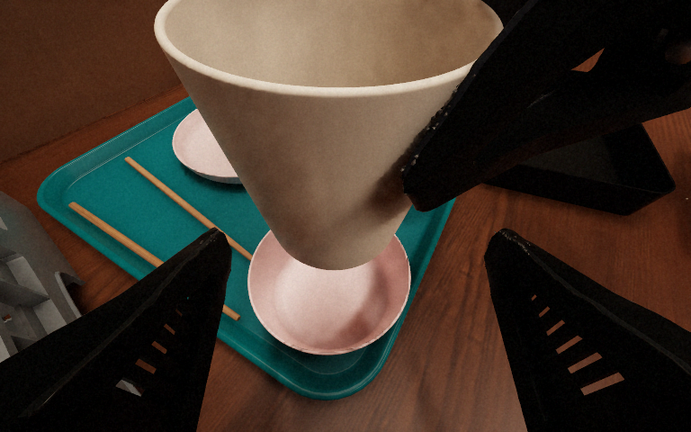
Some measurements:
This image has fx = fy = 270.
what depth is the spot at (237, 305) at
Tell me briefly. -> It's roughly 23.2 cm from the lens.
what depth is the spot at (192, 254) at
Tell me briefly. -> It's roughly 7.4 cm from the lens.
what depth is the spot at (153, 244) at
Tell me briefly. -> It's roughly 26.9 cm from the lens.
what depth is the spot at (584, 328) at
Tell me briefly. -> It's roughly 6.0 cm from the lens.
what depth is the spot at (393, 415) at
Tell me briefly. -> It's roughly 19.1 cm from the lens.
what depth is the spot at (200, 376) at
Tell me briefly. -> It's roughly 8.0 cm from the lens.
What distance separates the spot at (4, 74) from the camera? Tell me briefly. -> Estimated at 31.6 cm.
